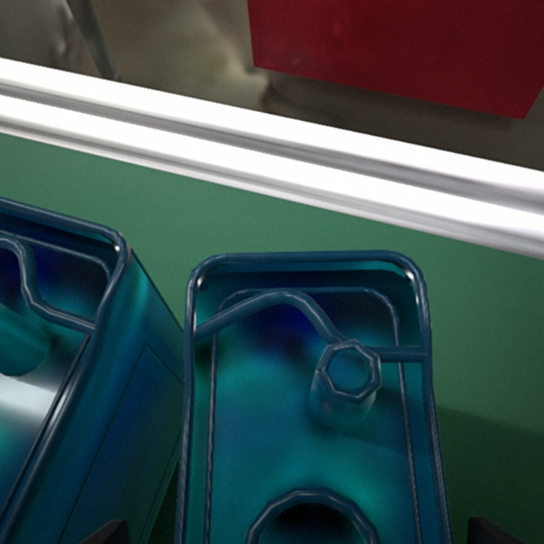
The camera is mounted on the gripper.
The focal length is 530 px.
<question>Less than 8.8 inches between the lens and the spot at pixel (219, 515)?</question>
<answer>Yes.</answer>
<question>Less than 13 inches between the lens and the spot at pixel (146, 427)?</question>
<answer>Yes.</answer>
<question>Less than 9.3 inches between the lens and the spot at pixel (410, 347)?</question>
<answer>Yes.</answer>
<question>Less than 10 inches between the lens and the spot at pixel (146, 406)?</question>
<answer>Yes.</answer>
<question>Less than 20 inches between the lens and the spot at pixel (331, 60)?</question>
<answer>No.</answer>
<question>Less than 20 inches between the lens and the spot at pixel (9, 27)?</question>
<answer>No.</answer>
